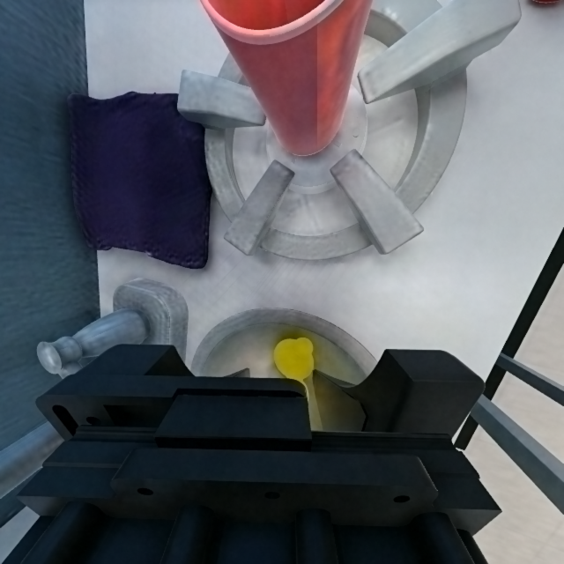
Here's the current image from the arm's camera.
what's the real distance the point at (92, 113) to the point at (415, 332)
Answer in centimeters. Just the number.
25.6
I need to know if the point at (123, 322) is closer than 8 centimeters to the camera.
nope
So is the point at (305, 503) further from the camera than 4.6 centimeters, would you say?
nope
The point at (406, 341) vs the point at (379, 378): is the first one nearer the camera?
nope
